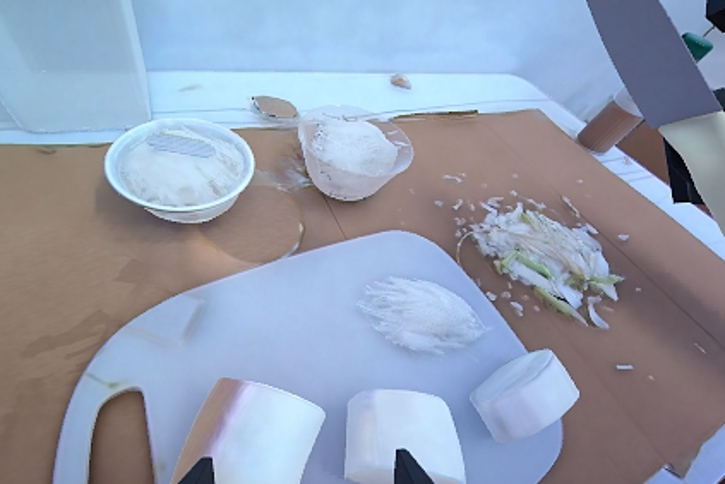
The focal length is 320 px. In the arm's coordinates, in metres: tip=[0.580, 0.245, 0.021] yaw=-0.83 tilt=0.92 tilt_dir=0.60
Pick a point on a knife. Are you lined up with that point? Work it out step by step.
Knife: at (619, 9)
Where the gripper would land if lowered vertically: (281, 473)
Error right in the image ~ 0.111 m
Error up in the image ~ 0.148 m
Image right, in the arm's axes = (cos(yaw), sin(yaw)) = (cos(-0.83), sin(-0.83)) = (0.675, -0.738)
Image up, in the arm's axes = (-sin(yaw), cos(yaw)) = (0.738, 0.675)
Move = error right * image right + error up * image up = 0.111 * (0.675, -0.738) + 0.148 * (0.738, 0.675) = (0.184, 0.018) m
Goal = tip + move = (0.580, 0.245) + (0.184, 0.018) = (0.764, 0.263) m
Length of the move = sqrt(0.184**2 + 0.018**2) = 0.185 m
Lined up (within 0.02 m)? 0.185 >= 0.02, so no
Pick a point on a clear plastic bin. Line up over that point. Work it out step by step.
Clear plastic bin: at (52, 11)
Where the gripper would land if lowered vertically: (281, 473)
Error right in the image ~ -0.206 m
Error up in the image ~ 0.286 m
Image right, in the arm's axes = (cos(yaw), sin(yaw)) = (cos(-0.83), sin(-0.83)) = (0.675, -0.738)
Image up, in the arm's axes = (-sin(yaw), cos(yaw)) = (0.738, 0.675)
Move = error right * image right + error up * image up = -0.206 * (0.675, -0.738) + 0.286 * (0.738, 0.675) = (0.072, 0.345) m
Goal = tip + move = (0.580, 0.245) + (0.072, 0.345) = (0.652, 0.590) m
Length of the move = sqrt(0.072**2 + 0.345**2) = 0.352 m
Lined up already (within 0.02 m)? 0.352 >= 0.02, so no
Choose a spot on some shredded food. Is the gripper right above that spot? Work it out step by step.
Shredded food: at (160, 184)
Where the gripper would land if lowered vertically: (281, 473)
Error right in the image ~ -0.104 m
Error up in the image ~ 0.174 m
Image right, in the arm's axes = (cos(yaw), sin(yaw)) = (cos(-0.83), sin(-0.83)) = (0.675, -0.738)
Image up, in the arm's axes = (-sin(yaw), cos(yaw)) = (0.738, 0.675)
Move = error right * image right + error up * image up = -0.104 * (0.675, -0.738) + 0.174 * (0.738, 0.675) = (0.058, 0.194) m
Goal = tip + move = (0.580, 0.245) + (0.058, 0.194) = (0.638, 0.439) m
Length of the move = sqrt(0.058**2 + 0.194**2) = 0.202 m
Lined up (within 0.02 m)? 0.202 >= 0.02, so no
